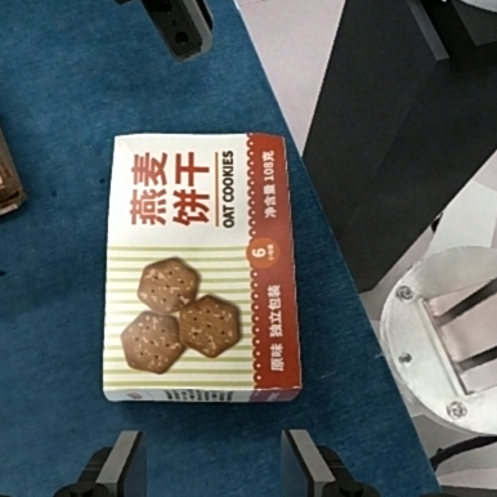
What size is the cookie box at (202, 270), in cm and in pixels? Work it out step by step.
Physical size ~ 15.2 cm
Edge pixels: (202, 135), (202, 401)
Apparent size = 401 - 135 = 266 px
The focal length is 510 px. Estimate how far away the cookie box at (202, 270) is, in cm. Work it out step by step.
Depth = focal length * physical size / apparent size = 510 * 15.2 / 266 = 29.1 cm
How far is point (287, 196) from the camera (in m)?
0.281
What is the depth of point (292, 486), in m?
0.136
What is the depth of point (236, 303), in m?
0.265
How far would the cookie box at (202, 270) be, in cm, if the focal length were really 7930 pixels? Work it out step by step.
Depth = focal length * physical size / apparent size = 7930 * 15.2 / 266 = 453.1 cm
